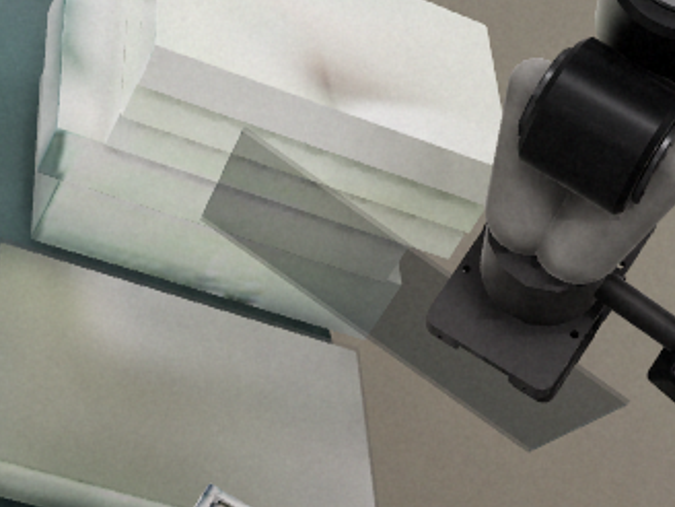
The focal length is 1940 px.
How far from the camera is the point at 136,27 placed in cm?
116.2

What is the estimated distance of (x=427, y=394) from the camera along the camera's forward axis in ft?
8.372

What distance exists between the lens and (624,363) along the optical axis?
111.13 inches

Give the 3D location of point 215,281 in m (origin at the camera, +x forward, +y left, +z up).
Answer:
(1.225, 0.077, -0.018)

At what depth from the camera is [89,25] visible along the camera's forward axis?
1.228 meters

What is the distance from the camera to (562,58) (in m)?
0.786

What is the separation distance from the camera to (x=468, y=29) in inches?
50.33

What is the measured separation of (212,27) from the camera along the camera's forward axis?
1.130 meters

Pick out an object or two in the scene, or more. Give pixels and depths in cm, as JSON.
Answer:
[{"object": "transparent sheet", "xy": [344, 256], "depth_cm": 102.6}]

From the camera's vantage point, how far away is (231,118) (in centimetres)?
113.2

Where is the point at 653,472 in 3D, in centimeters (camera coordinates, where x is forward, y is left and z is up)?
(265.7, -43.4, -30.1)
